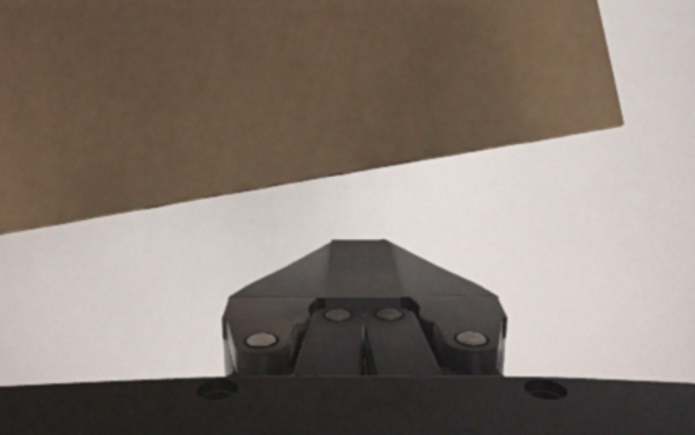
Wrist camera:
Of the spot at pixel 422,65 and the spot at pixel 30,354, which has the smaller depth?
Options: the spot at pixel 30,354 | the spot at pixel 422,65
the spot at pixel 422,65
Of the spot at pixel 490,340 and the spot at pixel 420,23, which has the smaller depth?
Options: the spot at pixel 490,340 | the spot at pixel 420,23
the spot at pixel 490,340
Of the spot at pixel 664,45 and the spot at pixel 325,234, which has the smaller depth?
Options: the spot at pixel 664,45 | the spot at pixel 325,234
the spot at pixel 664,45
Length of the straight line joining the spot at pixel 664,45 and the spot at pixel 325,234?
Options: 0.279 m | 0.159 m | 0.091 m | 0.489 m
0.159 m
